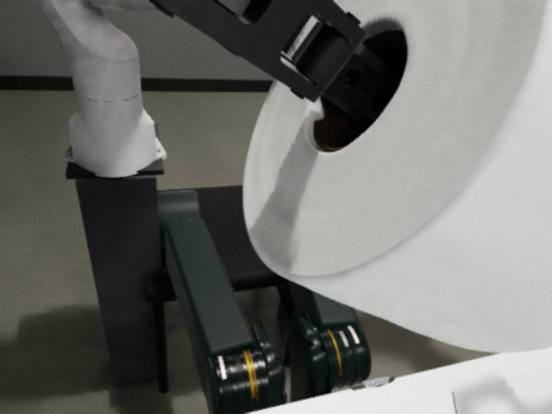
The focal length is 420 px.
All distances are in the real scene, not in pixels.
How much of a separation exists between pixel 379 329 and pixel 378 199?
4.585ft

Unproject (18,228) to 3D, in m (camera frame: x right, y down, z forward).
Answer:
(-0.980, 0.081, 1.612)

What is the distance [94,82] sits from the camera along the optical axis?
688mm

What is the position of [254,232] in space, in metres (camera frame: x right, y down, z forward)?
(-0.008, 0.009, 0.157)

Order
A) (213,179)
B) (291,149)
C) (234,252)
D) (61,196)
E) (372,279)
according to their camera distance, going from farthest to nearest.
1. (213,179)
2. (61,196)
3. (234,252)
4. (291,149)
5. (372,279)

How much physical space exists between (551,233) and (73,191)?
6.474ft

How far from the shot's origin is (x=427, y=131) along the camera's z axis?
10.8 centimetres

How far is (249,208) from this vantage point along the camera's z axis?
0.167 meters

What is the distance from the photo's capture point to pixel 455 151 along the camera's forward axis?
0.321 feet

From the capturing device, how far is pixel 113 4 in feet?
2.091

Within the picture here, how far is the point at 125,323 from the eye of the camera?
1.011 meters

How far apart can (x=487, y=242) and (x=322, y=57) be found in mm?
66

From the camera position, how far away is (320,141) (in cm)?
15.3

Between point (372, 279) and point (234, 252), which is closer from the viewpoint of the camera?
point (372, 279)

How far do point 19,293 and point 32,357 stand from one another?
0.268m

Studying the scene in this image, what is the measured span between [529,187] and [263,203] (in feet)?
0.294

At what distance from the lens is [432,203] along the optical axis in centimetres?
9.7

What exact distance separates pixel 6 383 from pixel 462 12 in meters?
1.369

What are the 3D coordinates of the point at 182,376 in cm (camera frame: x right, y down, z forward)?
(-26.4, 48.0, 119.5)

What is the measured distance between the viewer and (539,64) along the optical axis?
0.294 ft

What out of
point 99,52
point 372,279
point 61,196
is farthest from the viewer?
point 61,196

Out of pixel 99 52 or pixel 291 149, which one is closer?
pixel 291 149

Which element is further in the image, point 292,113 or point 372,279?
point 292,113
